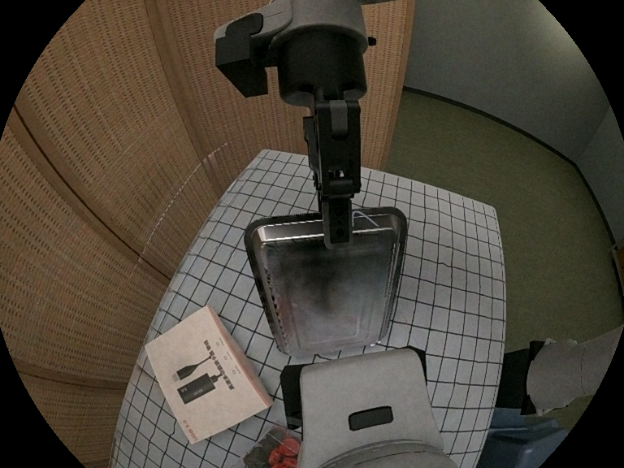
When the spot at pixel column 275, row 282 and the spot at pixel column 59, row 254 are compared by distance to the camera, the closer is the spot at pixel column 275, row 282.
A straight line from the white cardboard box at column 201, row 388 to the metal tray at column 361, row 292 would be 28.9 centimeters long.
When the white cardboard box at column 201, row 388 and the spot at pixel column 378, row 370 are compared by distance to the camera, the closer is the spot at pixel column 378, row 370.
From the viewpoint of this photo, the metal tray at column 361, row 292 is 25.6 centimeters away.
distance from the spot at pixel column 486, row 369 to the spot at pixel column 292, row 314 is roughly 39.7 centimeters
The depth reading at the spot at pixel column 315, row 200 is 51.7 centimeters.
